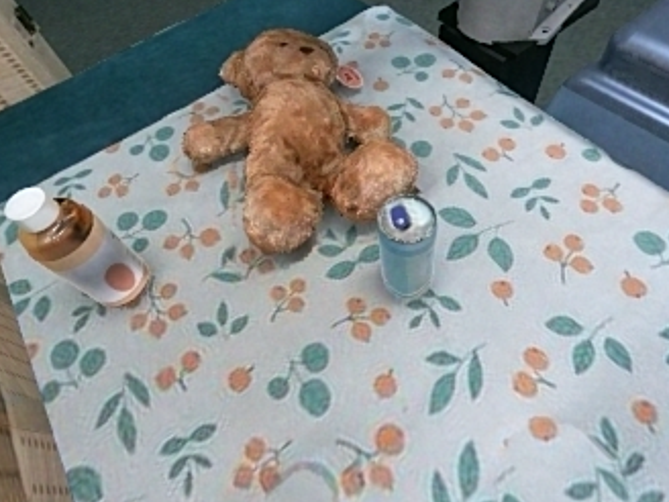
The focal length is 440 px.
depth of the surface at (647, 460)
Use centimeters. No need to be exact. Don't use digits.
forty centimetres
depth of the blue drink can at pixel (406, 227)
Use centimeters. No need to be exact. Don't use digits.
thirty-nine centimetres
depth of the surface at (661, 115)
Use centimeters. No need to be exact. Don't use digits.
sixty-three centimetres
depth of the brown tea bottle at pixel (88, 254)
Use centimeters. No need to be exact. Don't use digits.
forty-four centimetres
